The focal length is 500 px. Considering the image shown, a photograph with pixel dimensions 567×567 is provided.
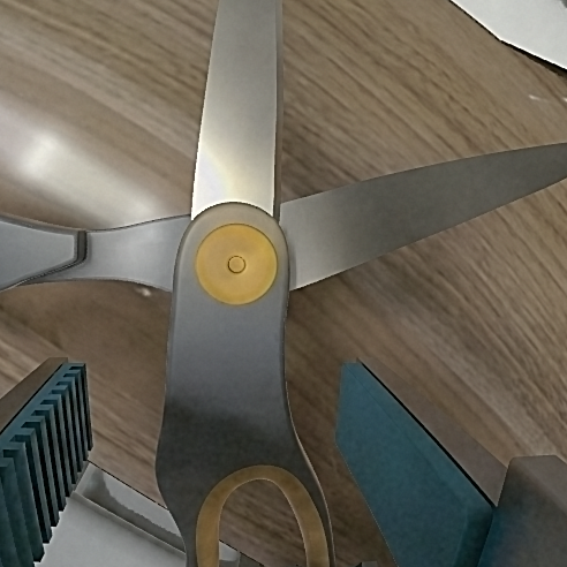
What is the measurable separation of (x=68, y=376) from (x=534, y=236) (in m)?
0.170

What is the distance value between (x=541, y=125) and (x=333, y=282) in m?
0.104

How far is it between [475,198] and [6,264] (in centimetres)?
8.9

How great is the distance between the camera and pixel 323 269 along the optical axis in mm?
93

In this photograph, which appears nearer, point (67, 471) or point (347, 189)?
point (67, 471)

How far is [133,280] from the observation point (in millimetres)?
89

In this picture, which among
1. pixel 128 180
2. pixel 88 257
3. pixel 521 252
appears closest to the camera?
pixel 88 257

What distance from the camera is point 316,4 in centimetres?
15.6

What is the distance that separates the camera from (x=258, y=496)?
175 millimetres

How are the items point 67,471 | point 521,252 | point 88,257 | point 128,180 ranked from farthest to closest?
point 521,252
point 128,180
point 88,257
point 67,471

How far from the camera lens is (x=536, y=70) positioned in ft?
0.556

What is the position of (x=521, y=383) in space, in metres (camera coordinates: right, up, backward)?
(0.097, -0.034, -0.185)

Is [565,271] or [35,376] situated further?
[565,271]

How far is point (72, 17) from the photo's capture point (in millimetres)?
144

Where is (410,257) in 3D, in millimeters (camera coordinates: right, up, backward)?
(44, 10, -171)

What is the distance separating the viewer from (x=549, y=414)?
19.0 centimetres

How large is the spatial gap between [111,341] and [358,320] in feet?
0.277

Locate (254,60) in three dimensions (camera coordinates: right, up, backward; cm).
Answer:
(-0.4, 4.1, -8.6)

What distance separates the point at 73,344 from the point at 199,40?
11.1cm

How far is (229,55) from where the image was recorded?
0.085 m

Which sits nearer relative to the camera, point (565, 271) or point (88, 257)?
point (88, 257)

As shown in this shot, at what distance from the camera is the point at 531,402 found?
18.7 cm

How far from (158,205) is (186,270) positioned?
0.078 metres
